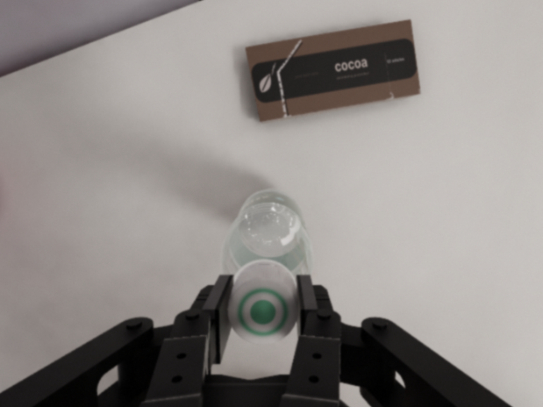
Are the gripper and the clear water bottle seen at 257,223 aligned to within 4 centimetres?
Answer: Yes
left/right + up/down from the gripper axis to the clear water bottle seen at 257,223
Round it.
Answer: The in-plane displacement from the gripper axis to the clear water bottle seen at 257,223 amounts to 1 centimetre to the left and 3 centimetres up.
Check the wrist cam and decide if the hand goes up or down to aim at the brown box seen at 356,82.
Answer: In the camera picture, the vertical way to aim at the brown box is up.
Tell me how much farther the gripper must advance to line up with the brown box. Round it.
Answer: The fingertips would come level with the brown box after a forward move of 16 centimetres.
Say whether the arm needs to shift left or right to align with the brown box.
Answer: Compared with the jaws, the brown box is off to the right.
